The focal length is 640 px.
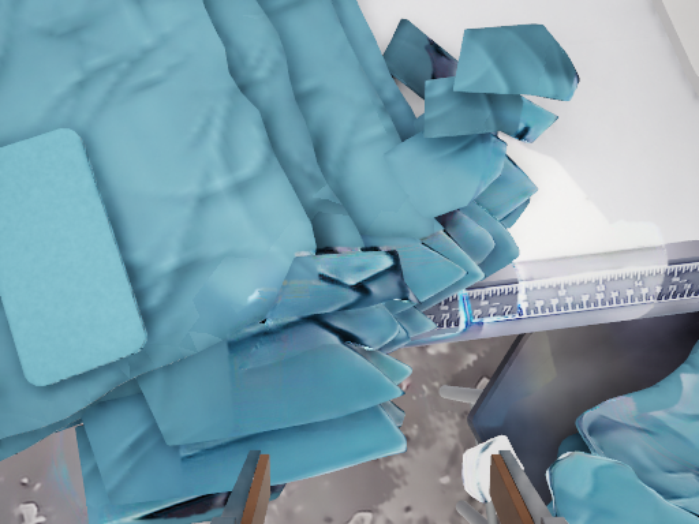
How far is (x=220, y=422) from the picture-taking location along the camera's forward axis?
0.319 metres

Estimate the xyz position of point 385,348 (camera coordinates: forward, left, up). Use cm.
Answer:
(35.4, -2.0, -4.8)

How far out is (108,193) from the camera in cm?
32.5

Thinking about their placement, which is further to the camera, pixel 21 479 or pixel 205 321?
pixel 21 479

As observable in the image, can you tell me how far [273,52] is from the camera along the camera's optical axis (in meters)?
0.366

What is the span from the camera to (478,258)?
0.397m

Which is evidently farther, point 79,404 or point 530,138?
point 530,138

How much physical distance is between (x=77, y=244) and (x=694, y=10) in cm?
40.2

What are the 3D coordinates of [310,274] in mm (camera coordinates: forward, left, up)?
(320, 19, -6)

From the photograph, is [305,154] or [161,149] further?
[305,154]

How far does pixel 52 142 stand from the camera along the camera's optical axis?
0.318 meters

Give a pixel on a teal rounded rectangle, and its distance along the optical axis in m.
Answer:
[70, 255], 0.310 m

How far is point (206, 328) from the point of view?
1.044ft

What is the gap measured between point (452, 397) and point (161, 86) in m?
0.806

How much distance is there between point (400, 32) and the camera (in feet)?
1.395

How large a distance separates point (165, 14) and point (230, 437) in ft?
0.739

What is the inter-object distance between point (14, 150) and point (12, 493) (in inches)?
37.41

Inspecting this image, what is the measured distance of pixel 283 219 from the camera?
329mm
